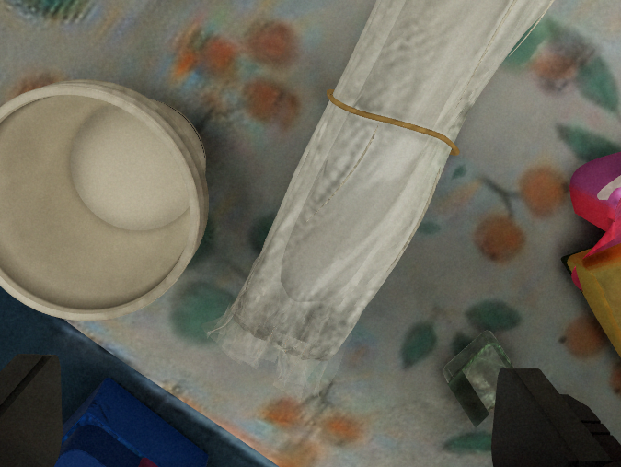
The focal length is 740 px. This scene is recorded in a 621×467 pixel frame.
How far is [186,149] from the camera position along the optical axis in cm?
23.5

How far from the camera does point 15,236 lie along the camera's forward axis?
25.1cm

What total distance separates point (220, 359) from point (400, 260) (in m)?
0.096

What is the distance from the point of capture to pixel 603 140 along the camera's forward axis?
32.6 centimetres

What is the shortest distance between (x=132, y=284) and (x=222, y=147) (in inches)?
3.47

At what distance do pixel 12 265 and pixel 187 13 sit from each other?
0.132 m

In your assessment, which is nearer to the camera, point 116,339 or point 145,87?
point 145,87

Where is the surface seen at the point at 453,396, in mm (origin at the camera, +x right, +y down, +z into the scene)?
(68, 77, 353)

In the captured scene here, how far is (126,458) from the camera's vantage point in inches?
12.22

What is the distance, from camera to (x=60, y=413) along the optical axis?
0.145m

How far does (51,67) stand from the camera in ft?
1.015

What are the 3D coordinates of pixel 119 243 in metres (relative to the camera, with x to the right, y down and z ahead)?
(-0.077, 0.004, 0.297)

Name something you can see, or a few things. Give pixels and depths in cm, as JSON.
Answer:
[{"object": "cup", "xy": [115, 190], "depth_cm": 30.9}, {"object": "small greenish block", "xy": [478, 369], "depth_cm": 33.4}]

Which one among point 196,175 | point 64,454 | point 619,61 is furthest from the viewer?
point 619,61

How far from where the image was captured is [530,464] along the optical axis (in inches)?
4.92

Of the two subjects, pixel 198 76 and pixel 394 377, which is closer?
pixel 198 76

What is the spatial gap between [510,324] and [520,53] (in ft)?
0.404

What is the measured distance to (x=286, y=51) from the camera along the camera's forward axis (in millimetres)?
314
